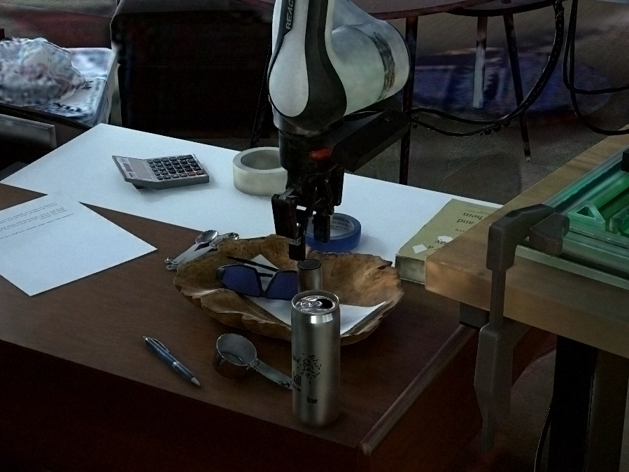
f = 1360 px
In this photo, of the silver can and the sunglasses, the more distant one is the sunglasses.
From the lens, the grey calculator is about 2.23 m away.
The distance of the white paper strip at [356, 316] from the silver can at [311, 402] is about 0.23 m.
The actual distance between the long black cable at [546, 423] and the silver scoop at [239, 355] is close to 0.40 m.
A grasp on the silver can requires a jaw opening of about 0.06 m.
